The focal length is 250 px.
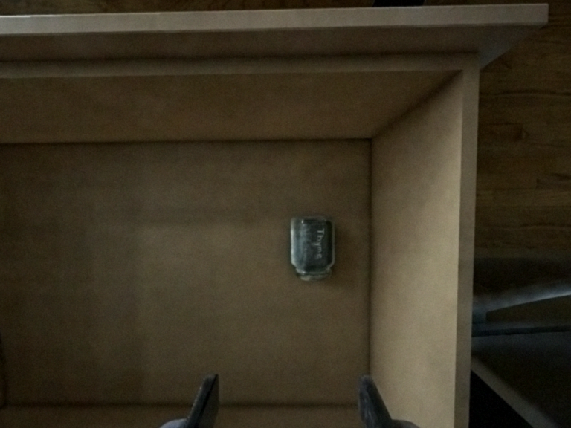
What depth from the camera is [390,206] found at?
0.332 m

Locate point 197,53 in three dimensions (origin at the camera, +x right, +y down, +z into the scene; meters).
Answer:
(-0.066, -0.120, 0.188)

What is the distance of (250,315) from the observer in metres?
0.422

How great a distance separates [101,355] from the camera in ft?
1.409

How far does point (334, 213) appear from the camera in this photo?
0.411m

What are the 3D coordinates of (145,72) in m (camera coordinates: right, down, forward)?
(-0.108, -0.109, 0.195)

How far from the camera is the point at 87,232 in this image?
41.8 centimetres

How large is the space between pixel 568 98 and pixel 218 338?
132.1cm

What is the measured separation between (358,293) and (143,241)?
36.7 cm

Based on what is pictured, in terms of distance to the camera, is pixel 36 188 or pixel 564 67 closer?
pixel 36 188

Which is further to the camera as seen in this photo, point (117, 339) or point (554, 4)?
point (554, 4)

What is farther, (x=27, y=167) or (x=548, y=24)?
(x=548, y=24)

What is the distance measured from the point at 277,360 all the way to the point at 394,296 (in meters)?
0.231

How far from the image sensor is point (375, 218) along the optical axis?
392 millimetres

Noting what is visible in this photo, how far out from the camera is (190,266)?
0.419 metres

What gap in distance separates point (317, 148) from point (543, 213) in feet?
3.259

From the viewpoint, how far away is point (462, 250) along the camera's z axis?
0.199 m
